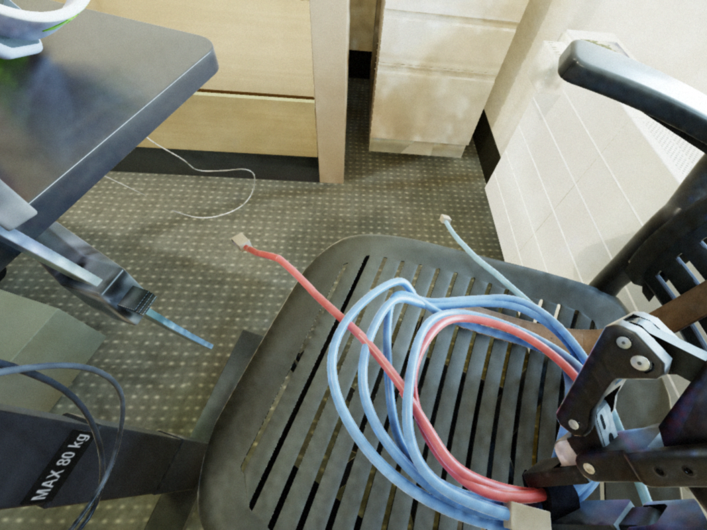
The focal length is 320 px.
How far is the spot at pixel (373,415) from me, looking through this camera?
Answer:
Roughly 6.8 inches
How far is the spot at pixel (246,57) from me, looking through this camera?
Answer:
Roughly 33.3 inches
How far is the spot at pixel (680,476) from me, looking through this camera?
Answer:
Roughly 4.3 inches
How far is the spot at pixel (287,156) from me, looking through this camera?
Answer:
Roughly 43.9 inches
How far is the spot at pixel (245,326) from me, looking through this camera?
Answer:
Roughly 35.5 inches
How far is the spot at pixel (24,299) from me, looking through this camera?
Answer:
Roughly 28.6 inches
